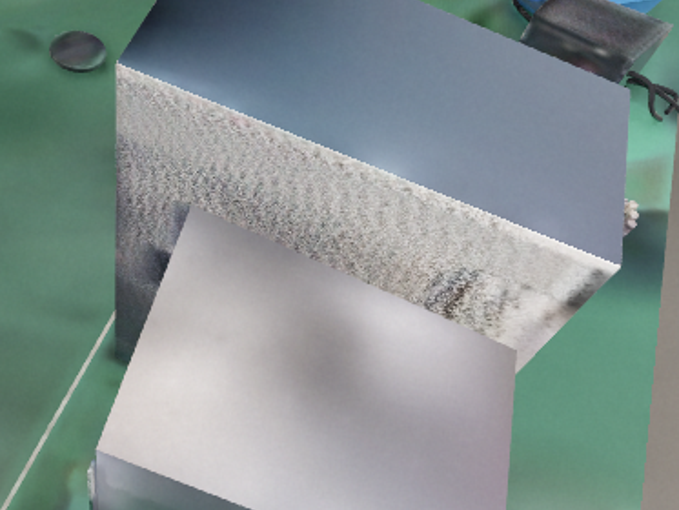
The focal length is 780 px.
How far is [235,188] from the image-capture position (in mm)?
557

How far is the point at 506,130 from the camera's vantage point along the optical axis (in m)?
0.553

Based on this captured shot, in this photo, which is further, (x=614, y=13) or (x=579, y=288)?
(x=614, y=13)

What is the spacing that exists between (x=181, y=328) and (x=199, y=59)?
17.8cm

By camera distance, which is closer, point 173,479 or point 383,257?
point 173,479

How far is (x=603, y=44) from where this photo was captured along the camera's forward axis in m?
1.187

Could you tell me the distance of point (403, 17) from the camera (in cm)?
59.5

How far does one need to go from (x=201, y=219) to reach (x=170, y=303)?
0.069 m

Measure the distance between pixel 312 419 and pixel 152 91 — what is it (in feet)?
0.764

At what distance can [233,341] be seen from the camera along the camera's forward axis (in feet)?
1.554

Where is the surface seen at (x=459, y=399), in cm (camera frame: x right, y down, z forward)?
(7.7, 9.2, 48.8)

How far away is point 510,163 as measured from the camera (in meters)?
0.536

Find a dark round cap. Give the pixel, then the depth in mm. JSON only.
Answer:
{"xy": [66, 44], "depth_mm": 1042}

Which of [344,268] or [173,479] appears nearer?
[173,479]

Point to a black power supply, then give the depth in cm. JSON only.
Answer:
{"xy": [590, 40], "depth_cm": 118.9}

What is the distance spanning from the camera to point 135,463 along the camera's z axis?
41.7 cm

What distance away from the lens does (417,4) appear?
608 mm

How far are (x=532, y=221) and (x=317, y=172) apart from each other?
14.5 centimetres

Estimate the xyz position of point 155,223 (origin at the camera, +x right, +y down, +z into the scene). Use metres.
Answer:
(-0.144, -0.024, 0.616)
